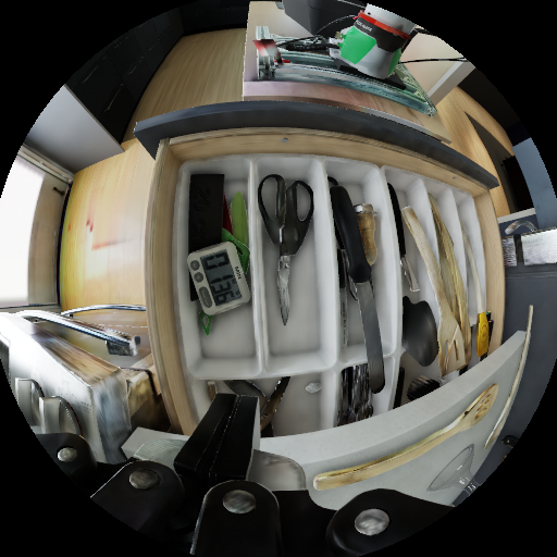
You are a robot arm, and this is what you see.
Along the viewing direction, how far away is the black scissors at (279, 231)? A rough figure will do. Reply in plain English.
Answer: Somewhere near 25 centimetres.
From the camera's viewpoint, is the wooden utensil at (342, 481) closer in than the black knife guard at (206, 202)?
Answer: yes
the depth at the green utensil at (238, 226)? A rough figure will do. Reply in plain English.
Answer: Roughly 26 centimetres from the viewpoint.
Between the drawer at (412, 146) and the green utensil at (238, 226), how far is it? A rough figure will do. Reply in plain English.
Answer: About 28 centimetres apart.
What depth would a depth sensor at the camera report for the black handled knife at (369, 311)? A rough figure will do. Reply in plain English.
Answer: Close to 23 centimetres.
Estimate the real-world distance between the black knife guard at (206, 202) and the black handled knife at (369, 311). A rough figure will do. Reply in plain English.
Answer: About 25 centimetres.
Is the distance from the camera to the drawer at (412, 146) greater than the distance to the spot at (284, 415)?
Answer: no
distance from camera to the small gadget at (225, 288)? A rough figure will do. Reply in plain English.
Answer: I'd say 24 centimetres.
